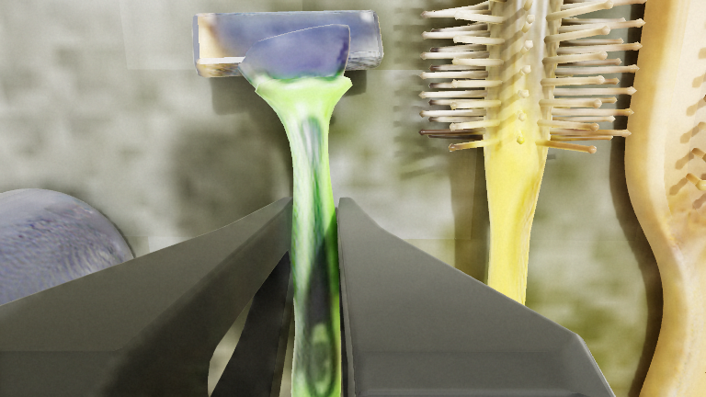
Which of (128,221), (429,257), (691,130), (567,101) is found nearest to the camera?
(429,257)

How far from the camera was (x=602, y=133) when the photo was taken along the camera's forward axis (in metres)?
0.09

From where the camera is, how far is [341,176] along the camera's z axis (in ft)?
0.41

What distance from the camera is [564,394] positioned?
3.0 centimetres

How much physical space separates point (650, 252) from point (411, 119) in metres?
0.08

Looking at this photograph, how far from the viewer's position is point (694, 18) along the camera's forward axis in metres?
0.10

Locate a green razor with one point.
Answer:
(307, 70)

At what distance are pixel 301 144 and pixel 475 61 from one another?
3.8 cm

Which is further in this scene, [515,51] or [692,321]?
[692,321]

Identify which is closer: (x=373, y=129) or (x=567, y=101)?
(x=567, y=101)

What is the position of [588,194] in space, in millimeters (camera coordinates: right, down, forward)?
(67, -1, 125)

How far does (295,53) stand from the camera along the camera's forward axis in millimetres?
90

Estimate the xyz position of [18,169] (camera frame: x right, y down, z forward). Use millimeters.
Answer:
(-97, -8, 127)

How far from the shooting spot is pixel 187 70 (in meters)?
0.12

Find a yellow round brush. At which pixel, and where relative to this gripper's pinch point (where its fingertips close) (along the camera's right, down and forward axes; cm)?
[508,132], offset (4.2, -1.9, -1.6)

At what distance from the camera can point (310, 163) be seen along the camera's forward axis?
0.09m

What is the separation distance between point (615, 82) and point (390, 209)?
2.49 inches

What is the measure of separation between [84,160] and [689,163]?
0.527 ft

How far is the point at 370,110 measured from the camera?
120mm
